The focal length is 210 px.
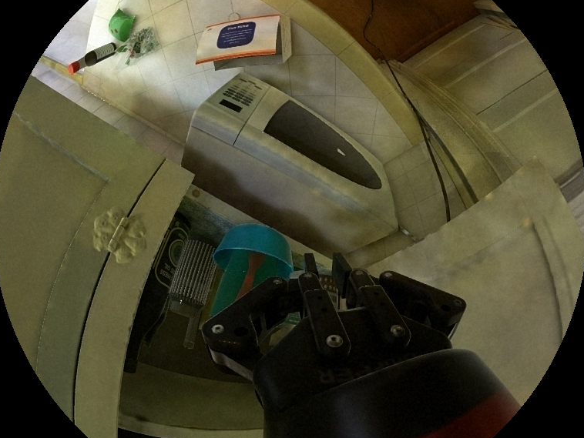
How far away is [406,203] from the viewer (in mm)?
456

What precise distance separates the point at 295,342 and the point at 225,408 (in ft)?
1.013

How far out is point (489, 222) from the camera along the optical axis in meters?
0.185

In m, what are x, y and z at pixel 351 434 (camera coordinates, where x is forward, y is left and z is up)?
(0.020, -0.010, -0.037)

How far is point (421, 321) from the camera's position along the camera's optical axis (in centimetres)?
9.3

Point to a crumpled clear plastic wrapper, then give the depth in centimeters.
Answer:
(135, 48), 28.4 centimeters

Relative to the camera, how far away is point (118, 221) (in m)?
0.156

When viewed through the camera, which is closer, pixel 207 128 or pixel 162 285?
pixel 162 285

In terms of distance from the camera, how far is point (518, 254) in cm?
13.6

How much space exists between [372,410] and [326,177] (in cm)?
33.5

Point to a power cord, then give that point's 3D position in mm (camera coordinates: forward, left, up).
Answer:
(427,142), at (365, -300, 169)

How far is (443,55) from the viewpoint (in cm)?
62.0

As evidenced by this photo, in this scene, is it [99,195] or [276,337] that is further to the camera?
[276,337]

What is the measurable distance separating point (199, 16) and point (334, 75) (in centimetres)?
36.1

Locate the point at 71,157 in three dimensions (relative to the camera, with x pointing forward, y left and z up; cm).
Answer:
(13.1, 25.8, 7.2)

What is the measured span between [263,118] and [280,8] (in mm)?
280

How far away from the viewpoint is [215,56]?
231 millimetres

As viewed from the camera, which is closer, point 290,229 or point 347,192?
point 347,192

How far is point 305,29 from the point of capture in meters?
0.309
